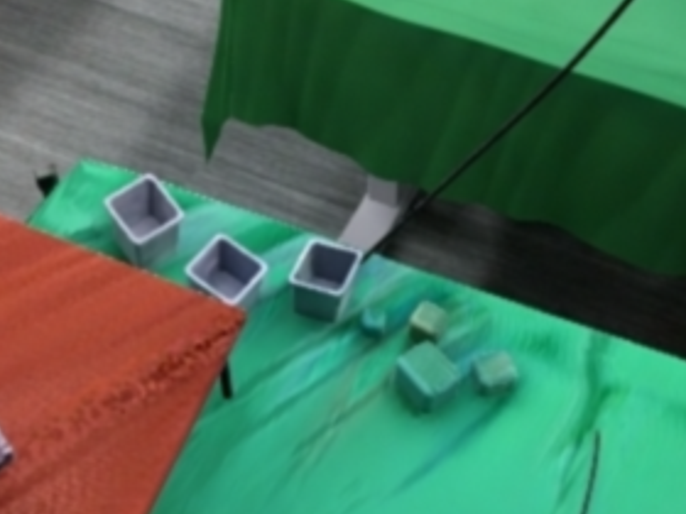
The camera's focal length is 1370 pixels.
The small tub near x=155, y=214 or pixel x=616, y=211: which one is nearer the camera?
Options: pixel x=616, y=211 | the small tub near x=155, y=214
the small tub near x=155, y=214

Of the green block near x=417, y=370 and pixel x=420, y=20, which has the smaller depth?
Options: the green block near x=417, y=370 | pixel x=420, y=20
the green block near x=417, y=370

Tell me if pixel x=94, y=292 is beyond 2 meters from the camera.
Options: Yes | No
No

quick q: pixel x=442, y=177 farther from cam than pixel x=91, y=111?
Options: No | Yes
No

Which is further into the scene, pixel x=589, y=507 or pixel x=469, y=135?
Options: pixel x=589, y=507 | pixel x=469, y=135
pixel x=469, y=135

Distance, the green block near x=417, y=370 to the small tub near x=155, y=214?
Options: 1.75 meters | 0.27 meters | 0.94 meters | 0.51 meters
0.27 meters

